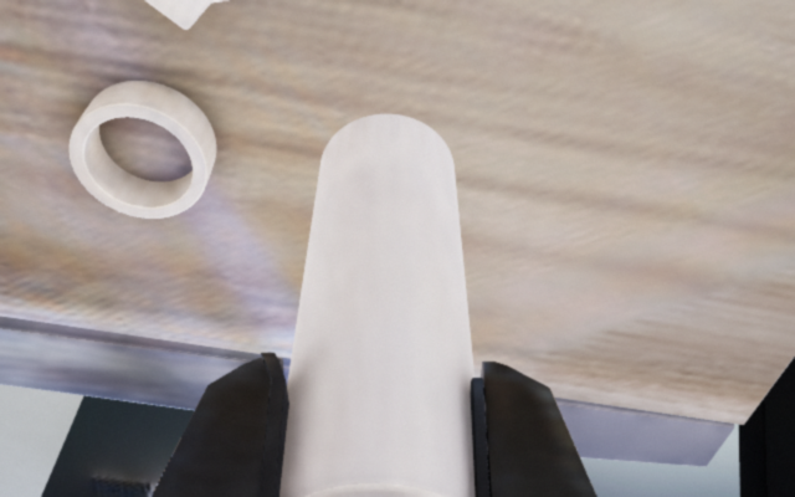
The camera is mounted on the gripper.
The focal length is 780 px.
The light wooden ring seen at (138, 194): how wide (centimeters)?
approx. 4 centimetres

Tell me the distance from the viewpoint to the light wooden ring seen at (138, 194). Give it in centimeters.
approx. 26 centimetres

